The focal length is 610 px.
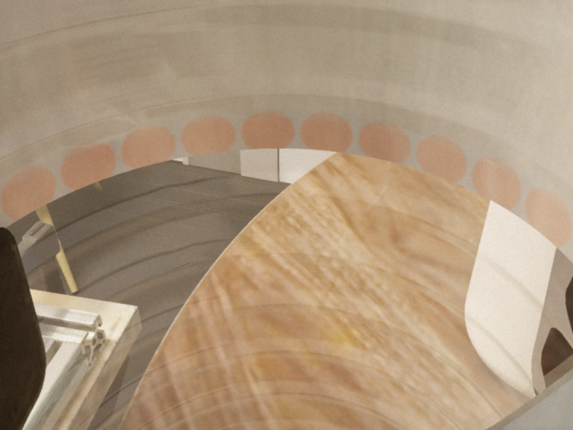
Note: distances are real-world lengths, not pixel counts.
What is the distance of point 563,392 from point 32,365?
6.6 cm

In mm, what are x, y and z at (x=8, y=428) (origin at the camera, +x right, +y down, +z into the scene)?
(-29, 22, 65)

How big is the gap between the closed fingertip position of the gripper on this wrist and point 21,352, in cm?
3.0

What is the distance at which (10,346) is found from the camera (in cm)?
6.5

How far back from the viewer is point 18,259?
0.220 feet

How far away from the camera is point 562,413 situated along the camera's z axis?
17mm

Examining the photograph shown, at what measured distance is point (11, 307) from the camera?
0.215ft

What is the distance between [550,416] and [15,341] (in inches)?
2.44

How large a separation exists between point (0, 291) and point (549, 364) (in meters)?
0.059

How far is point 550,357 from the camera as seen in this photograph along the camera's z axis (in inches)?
2.60

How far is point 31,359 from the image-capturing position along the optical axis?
2.76 inches

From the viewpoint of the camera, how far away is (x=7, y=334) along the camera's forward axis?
0.211 ft

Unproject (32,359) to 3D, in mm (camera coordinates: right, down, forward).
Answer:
(-29, 16, 70)

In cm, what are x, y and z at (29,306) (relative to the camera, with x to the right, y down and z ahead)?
(-2.9, 1.0, 7.0)

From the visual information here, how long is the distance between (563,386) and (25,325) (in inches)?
2.54

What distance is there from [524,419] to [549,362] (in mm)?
56

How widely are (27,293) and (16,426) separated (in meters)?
0.014

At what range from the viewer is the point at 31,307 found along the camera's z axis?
2.76 inches

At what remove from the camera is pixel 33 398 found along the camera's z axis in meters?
0.071
